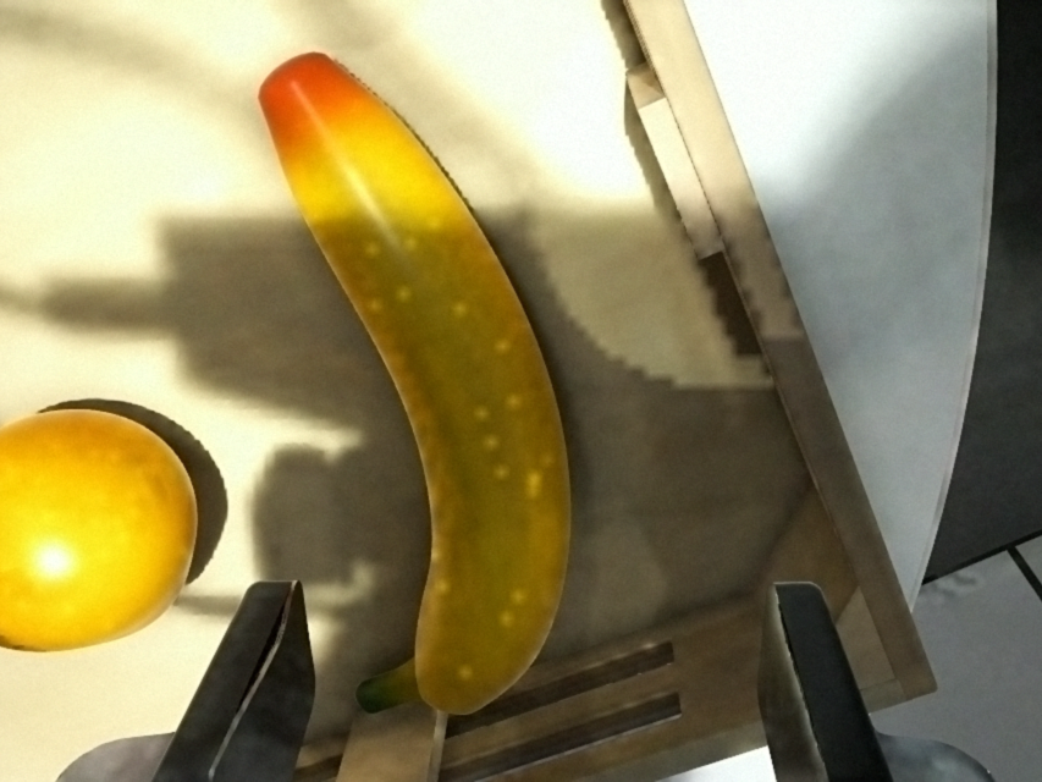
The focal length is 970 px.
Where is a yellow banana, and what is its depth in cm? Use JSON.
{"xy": [496, 375], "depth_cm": 21.3}
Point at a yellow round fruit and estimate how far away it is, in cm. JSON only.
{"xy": [75, 551], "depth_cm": 21.0}
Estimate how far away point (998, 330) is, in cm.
105.1
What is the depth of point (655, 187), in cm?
22.5
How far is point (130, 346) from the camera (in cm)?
24.3
